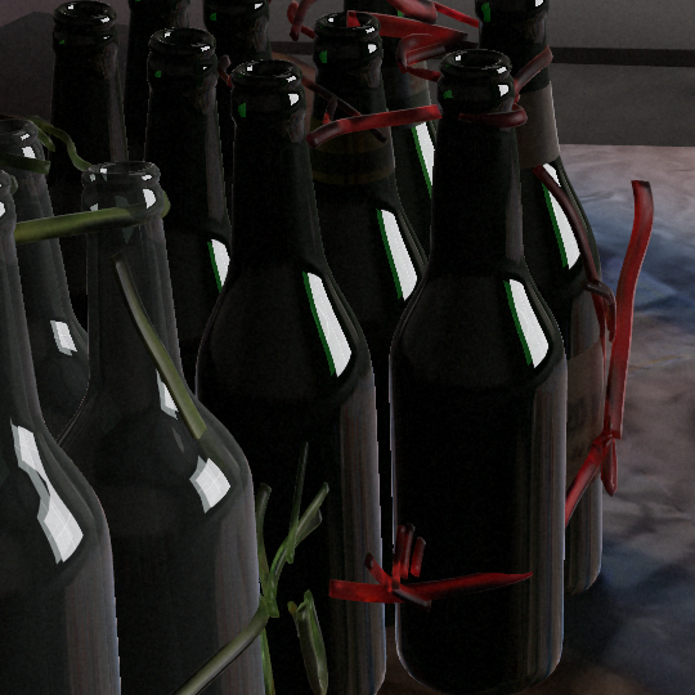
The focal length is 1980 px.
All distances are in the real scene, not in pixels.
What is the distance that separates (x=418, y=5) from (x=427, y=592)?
0.22 metres

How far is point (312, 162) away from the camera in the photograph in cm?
78.6

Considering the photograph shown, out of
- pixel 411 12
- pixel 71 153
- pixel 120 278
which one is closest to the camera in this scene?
pixel 120 278

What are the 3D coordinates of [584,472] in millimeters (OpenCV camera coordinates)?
(98, 52, 826)

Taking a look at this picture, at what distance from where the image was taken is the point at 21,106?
105.8 centimetres

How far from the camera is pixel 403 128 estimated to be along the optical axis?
0.84 m

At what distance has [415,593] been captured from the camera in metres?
0.77

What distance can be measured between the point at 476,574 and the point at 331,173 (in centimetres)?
16.7

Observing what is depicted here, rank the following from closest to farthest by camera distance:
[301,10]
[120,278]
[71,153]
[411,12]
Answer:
[120,278] → [71,153] → [411,12] → [301,10]

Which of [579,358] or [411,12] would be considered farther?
[579,358]

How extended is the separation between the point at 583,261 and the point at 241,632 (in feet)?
0.73

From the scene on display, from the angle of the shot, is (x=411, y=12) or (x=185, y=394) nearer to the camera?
(x=185, y=394)

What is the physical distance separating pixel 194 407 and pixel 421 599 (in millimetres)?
156

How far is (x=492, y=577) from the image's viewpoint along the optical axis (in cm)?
77.7

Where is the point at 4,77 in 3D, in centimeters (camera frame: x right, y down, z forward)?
(-19.2, -15.1, 110.5)

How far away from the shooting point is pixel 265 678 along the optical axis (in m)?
0.69

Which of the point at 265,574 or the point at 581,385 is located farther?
the point at 581,385

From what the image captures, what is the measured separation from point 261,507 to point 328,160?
148 mm

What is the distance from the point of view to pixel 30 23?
121.2 centimetres

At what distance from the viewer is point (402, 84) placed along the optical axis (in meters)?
0.84

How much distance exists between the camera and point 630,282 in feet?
2.76

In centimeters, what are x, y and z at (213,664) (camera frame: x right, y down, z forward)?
(-4.5, 10.5, 65.7)

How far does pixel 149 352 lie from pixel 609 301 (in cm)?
22.6
